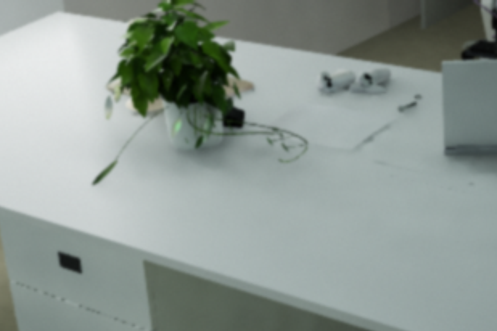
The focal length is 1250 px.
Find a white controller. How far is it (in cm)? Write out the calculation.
Pixel: (367, 85)
Opposite edges: (318, 81), (382, 81)
Apparent span = 382 - 318 = 64 px
Actual span ~ 17.9 cm
Depth = focal length * actual span / apparent span = 1250 * 17.9 / 64 = 349.6 cm
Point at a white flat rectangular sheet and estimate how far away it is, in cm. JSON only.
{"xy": [351, 130], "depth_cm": 314.7}
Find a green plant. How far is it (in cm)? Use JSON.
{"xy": [172, 55], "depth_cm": 301.0}
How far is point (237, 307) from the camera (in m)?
3.050
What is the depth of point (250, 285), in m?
2.524
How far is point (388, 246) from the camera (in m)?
2.592
